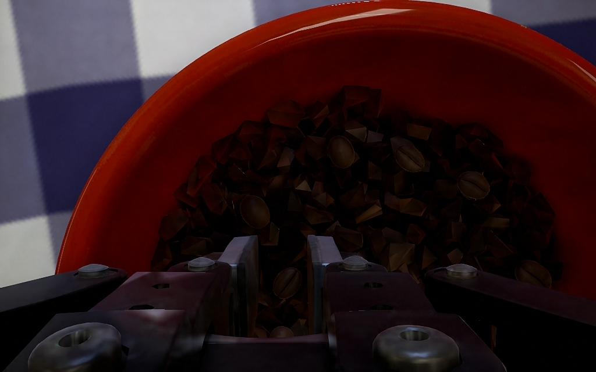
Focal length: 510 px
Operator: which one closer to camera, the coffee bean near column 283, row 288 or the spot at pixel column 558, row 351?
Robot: the spot at pixel column 558, row 351
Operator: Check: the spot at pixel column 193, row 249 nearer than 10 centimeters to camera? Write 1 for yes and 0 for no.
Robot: 0
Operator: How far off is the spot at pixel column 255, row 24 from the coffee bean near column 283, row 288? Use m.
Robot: 0.089 meters
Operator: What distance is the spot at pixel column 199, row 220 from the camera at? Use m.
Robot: 0.153 meters
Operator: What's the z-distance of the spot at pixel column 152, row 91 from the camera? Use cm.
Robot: 17.4 centimeters
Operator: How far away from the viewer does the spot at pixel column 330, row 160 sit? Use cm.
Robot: 16.2 centimeters
